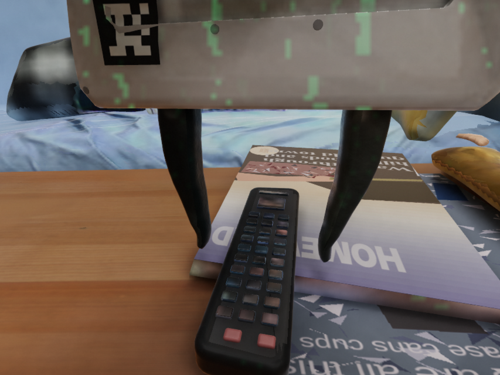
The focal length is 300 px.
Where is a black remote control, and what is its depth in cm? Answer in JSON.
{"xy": [267, 220], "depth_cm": 22.4}
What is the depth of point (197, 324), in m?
0.184
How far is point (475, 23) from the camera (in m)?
0.113
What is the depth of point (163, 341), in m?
0.174
